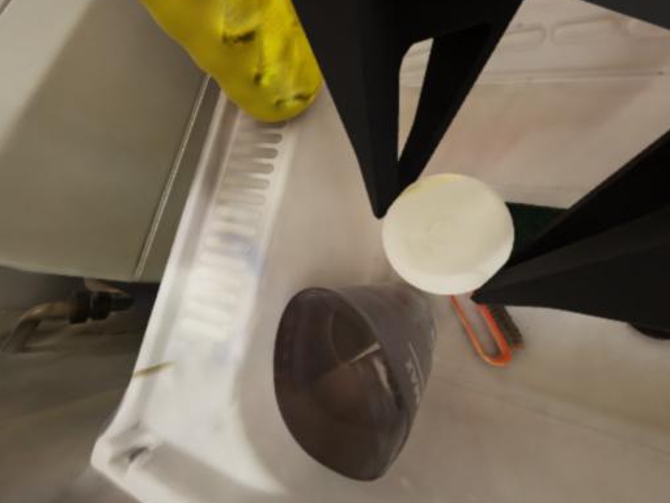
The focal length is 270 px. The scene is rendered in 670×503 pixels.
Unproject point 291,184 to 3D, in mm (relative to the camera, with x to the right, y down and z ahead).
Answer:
(-28, -45, 170)

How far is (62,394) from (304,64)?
0.279 meters

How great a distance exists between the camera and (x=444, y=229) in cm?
9.0

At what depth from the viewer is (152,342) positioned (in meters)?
0.161

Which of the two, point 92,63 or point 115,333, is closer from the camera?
point 92,63

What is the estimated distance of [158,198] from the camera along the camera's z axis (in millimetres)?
262

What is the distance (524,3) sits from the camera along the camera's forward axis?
0.193 meters

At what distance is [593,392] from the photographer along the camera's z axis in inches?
11.58

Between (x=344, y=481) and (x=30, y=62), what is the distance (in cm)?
33.0

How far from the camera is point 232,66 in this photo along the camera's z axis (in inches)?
4.62

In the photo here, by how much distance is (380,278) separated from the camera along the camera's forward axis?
0.375 m

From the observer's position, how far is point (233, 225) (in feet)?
0.551

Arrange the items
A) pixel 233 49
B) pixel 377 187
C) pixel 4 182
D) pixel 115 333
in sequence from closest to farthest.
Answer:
1. pixel 377 187
2. pixel 233 49
3. pixel 4 182
4. pixel 115 333

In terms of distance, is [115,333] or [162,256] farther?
[115,333]

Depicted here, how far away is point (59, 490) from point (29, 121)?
8.60 inches

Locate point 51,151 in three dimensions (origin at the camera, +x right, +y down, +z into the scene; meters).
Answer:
(-0.203, -0.074, 0.189)

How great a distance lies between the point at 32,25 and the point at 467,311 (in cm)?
47.0
